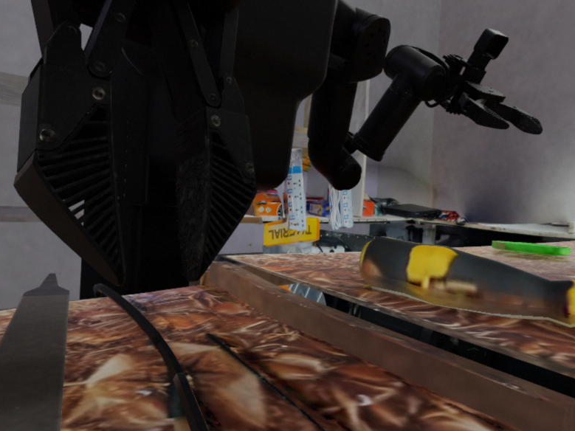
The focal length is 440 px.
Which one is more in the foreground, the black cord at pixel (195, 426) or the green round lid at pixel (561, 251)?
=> It's the black cord.
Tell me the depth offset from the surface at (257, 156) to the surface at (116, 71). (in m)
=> About 0.11 m further away.
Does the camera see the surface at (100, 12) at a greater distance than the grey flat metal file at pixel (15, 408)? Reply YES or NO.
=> YES.
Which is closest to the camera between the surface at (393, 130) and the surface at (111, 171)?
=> The nearer one is the surface at (111, 171).
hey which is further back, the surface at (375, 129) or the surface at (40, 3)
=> That's the surface at (375, 129).
